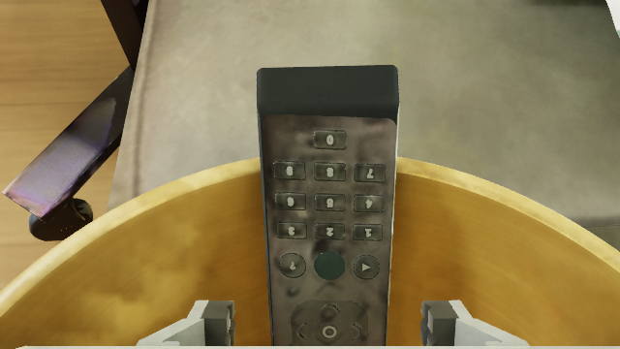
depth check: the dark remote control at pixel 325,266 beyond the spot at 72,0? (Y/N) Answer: N
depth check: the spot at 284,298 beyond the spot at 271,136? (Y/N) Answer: Y
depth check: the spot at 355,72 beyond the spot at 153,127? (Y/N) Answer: N
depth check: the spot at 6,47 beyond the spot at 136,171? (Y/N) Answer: Y
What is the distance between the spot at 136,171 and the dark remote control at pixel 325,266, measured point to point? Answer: approx. 18.6 centimetres
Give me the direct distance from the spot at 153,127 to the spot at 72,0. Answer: approx. 88.6 centimetres
